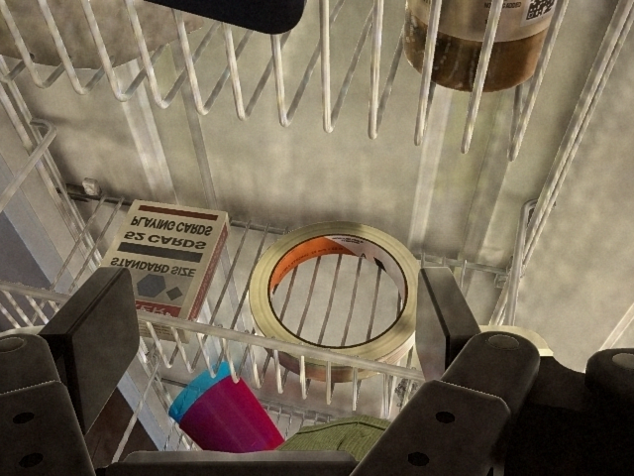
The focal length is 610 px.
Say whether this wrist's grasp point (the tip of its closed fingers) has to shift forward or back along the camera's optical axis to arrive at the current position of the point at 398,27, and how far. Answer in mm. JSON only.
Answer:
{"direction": "forward", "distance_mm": 125}

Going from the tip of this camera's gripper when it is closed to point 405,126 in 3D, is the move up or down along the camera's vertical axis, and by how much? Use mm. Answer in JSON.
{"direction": "up", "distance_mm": 73}

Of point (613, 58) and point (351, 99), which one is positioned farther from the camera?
point (351, 99)

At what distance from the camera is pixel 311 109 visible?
0.33 m

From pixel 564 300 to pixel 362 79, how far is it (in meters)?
0.21

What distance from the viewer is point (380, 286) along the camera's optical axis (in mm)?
445

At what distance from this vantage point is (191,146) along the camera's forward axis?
386 mm

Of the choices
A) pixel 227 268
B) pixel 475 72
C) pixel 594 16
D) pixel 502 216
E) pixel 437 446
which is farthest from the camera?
pixel 227 268

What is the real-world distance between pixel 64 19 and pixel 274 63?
8.0cm

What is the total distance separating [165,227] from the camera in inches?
15.08

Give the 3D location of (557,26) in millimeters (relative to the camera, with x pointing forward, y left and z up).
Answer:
(134, -53, 46)

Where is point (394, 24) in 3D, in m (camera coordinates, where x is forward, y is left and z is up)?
(0.280, -0.036, 0.097)

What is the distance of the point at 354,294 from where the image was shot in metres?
0.37

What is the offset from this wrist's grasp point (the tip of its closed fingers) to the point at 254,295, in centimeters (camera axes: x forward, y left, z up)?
(19.6, 2.6, -1.8)

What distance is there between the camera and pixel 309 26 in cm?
29.1

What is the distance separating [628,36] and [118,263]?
289mm

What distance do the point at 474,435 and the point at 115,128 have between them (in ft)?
1.14

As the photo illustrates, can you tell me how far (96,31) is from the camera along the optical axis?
0.17m

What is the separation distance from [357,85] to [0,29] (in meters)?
0.17

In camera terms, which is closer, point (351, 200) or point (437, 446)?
point (437, 446)

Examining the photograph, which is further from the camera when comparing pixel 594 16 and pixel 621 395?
pixel 594 16

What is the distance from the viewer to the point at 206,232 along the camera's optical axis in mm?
380

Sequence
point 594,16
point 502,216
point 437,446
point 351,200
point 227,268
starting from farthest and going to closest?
point 227,268 > point 351,200 > point 502,216 > point 594,16 > point 437,446

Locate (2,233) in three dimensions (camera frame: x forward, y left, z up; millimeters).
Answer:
(1107, 566, 8)

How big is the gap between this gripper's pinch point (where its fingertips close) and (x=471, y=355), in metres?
0.07

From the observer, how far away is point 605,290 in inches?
15.03

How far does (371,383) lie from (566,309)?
0.22m
